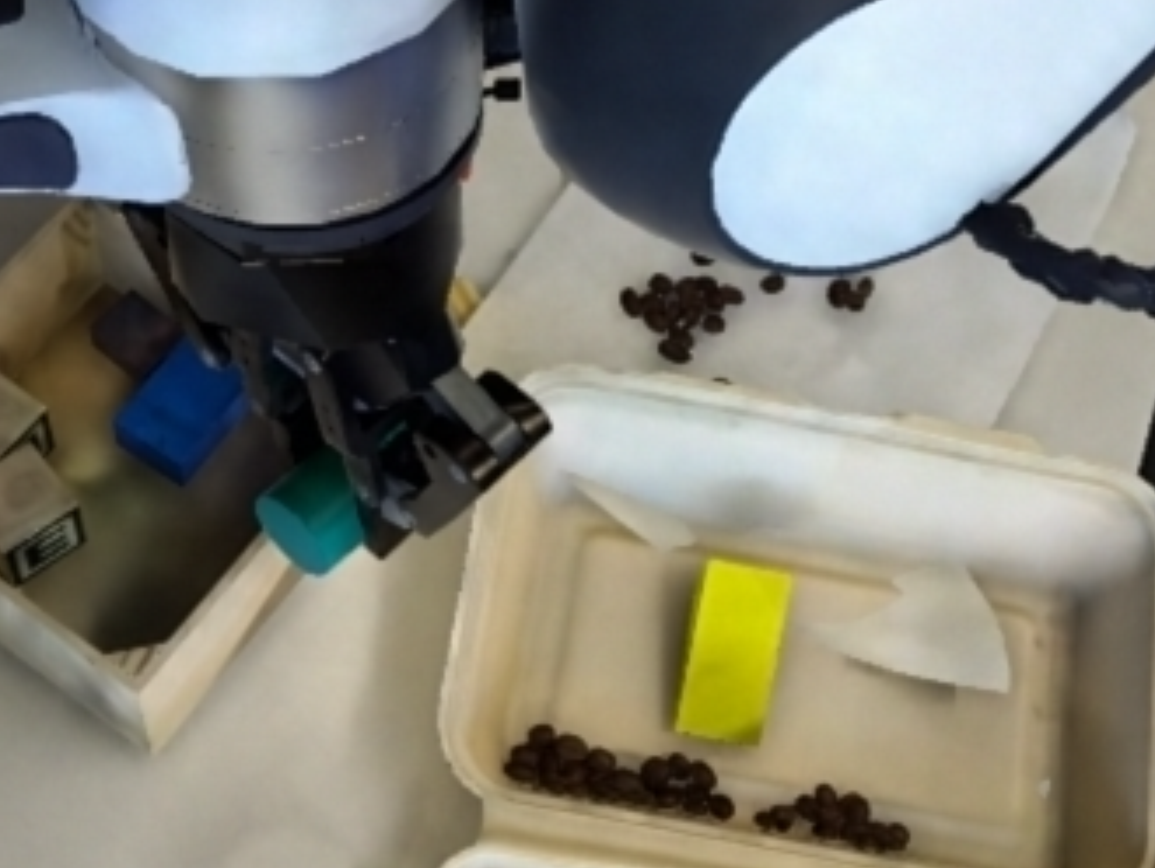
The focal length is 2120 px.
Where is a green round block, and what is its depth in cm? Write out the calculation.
Location: (320, 526)
Edge pixels: (287, 472), (351, 552)
Span in the image = √((351 − 287)² + (552 − 472)²) = 102 px
Physical span ≈ 2.9 cm
Depth = focal length × physical span / span in the image = 2120 × 2.9 / 102 = 60.3 cm
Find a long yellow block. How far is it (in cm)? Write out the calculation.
Location: (715, 701)
Edge pixels: (714, 737), (748, 564)
Span in the image = √((748 − 714)² + (737 − 564)²) = 176 px
Physical span ≈ 5.9 cm
Depth = focal length × physical span / span in the image = 2120 × 5.9 / 176 = 71.1 cm
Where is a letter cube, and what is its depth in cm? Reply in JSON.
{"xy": [8, 509], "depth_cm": 69.1}
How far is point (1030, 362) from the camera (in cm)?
79.5
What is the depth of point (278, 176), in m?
0.44
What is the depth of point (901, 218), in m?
0.34
